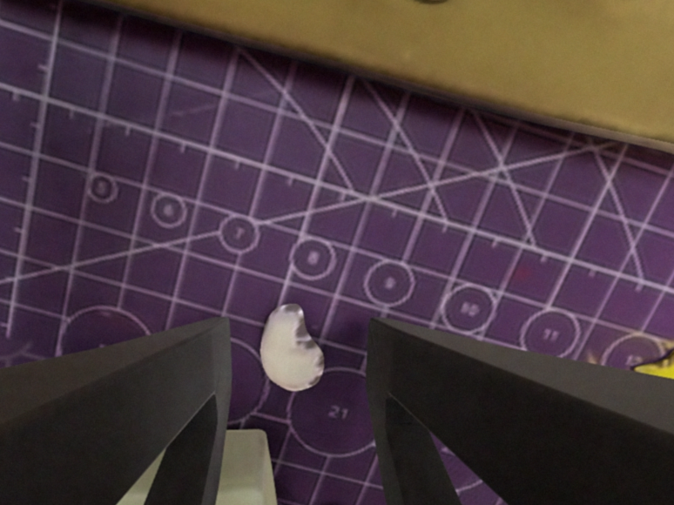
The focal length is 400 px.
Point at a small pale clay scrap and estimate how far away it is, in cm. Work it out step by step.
Location: (284, 332)
Endpoints: (262, 362), (311, 338)
Span in pixels = sqrt((311 - 262)^2 + (362 - 338)^2) = 55 px
Real span: about 1.1 cm
Depth = focal length * real span / span in pixels = 400 * 1.1 / 55 = 8.0 cm
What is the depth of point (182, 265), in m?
0.078
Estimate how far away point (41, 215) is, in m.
0.076
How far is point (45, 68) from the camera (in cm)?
7.0
